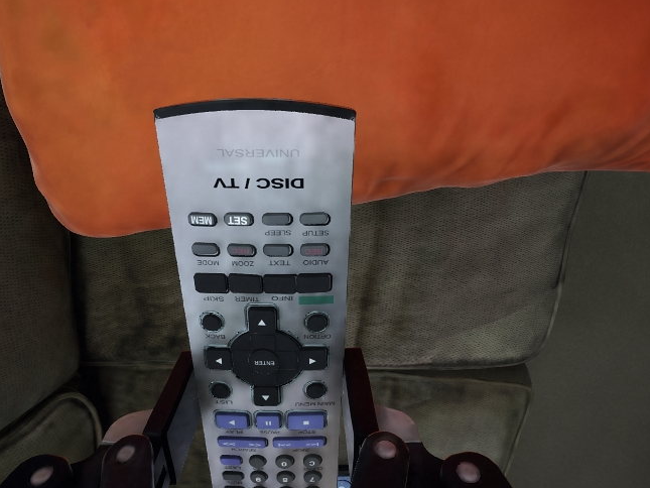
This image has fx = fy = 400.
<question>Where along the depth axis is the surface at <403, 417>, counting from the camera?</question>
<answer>11.5 cm</answer>
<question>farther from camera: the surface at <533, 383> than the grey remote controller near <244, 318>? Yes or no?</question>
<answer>Yes</answer>
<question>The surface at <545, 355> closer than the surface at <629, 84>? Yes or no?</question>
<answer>No</answer>
